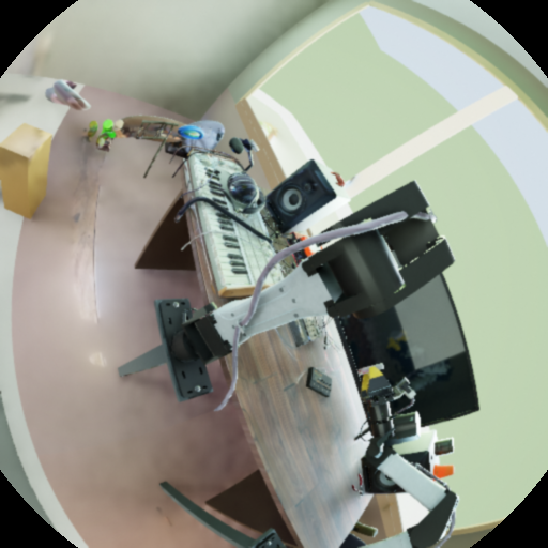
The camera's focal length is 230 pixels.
Checking: how far is the black headphones near (249,191) from my camera right now in cm? Reply in plain English.
Judging by eye, the black headphones near (249,191) are 65.8 cm from the camera.
What's the depth to the white keyboard synth near (244,270) in cm? Reply in plain English.
In this image, the depth of the white keyboard synth near (244,270) is roughly 61.6 cm.
Distance of the black speaker near (295,207) from the lens in cm? Reply in plain English.
In this image, the depth of the black speaker near (295,207) is roughly 85.0 cm.
Find out if the point at (227,465) is farther than 200 cm from the camera
Return a boolean.
false
I'm trying to tell which is farther from the camera, the small black synth near (315,380) or the point at (246,442). Reply in plain English.
Given the small black synth near (315,380) and the point at (246,442), the farther one from the lens is the point at (246,442).
Looking at this photo, what's the depth of the point at (452,415) in cm? Reply in plain English.
Measured from the camera, the point at (452,415) is 53.1 cm away.
